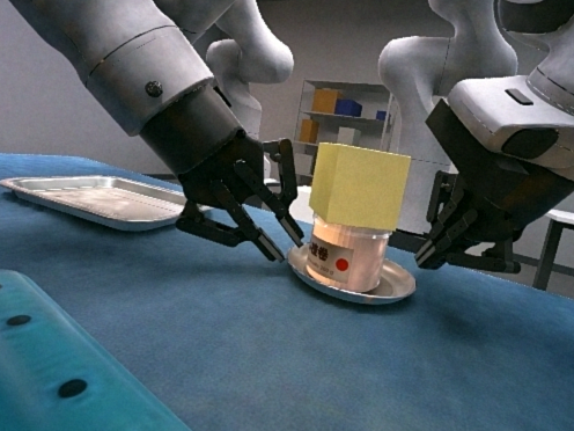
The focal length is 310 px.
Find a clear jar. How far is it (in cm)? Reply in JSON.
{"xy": [352, 272], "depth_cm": 29.1}
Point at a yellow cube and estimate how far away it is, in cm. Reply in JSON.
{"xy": [358, 174], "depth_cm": 27.3}
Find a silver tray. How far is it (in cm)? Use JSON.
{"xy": [140, 214], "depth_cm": 43.0}
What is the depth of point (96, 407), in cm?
9.6
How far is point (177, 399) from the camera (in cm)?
15.2
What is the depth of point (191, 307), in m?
0.232
